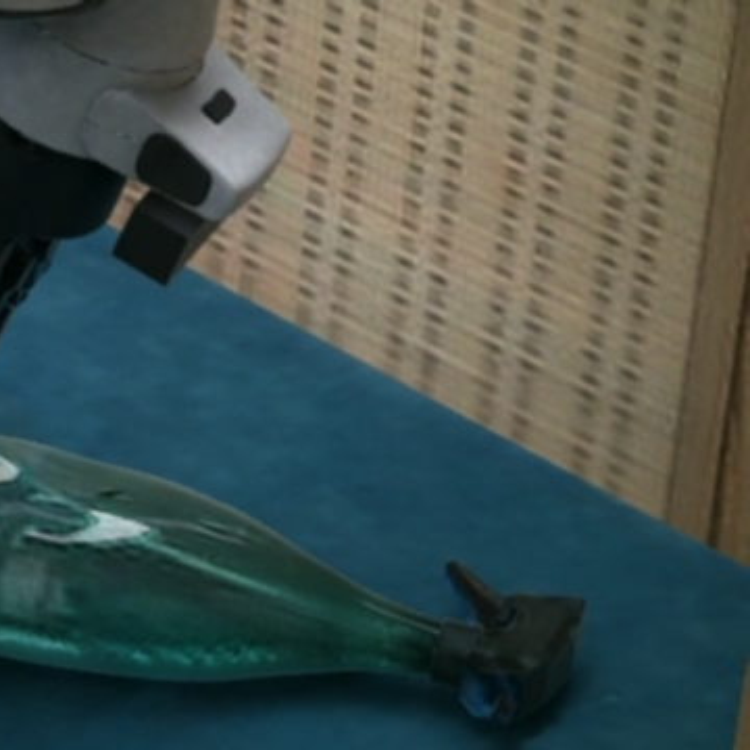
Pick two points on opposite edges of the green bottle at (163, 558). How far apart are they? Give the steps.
Actual size ≈ 8.3 cm
Edges: (134, 676), (182, 485)
Size in the image = √((182 − 134)² + (676 − 485)²) = 197 px
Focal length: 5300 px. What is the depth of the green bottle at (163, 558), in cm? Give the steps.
Depth = focal length × actual size ÷ size in the image = 5300 × 8.3 ÷ 197 = 223.3 cm
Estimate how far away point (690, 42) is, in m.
2.625
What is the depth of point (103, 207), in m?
2.109
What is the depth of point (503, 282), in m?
2.770
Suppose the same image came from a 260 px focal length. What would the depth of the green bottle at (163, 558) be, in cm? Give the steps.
Depth = focal length × actual size ÷ size in the image = 260 × 8.3 ÷ 197 = 11.0 cm
